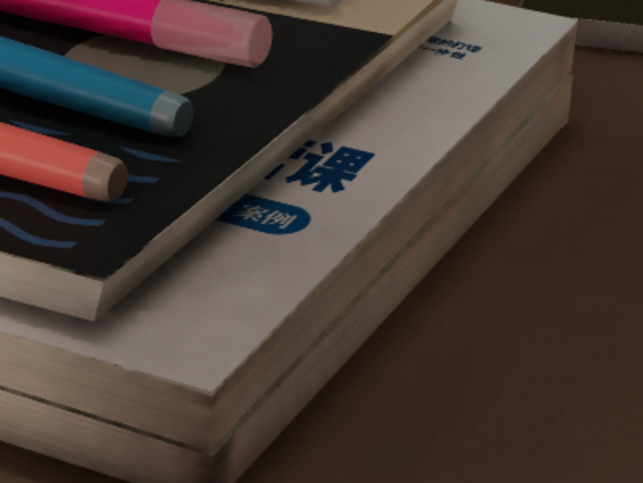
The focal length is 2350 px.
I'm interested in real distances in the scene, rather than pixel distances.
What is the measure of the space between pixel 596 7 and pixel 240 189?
22.3cm

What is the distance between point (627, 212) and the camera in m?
0.71

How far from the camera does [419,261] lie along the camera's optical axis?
0.67m

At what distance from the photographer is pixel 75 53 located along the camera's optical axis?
69.5 cm

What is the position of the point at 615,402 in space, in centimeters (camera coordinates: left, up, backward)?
(-7.7, -4.2, -62.2)

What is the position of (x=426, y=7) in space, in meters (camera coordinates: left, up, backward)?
(-0.032, 0.072, -0.725)

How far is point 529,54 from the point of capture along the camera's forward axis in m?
0.73

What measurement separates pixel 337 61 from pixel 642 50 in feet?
0.53

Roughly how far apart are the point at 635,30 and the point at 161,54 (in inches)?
7.56

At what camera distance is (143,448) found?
1.909 ft

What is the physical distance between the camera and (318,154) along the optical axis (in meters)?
0.67

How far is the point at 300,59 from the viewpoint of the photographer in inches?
27.11

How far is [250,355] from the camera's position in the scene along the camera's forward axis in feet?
1.90

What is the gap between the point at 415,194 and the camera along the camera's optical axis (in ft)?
2.15

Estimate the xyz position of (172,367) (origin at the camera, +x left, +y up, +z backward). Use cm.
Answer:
(3.6, -3.1, -57.3)
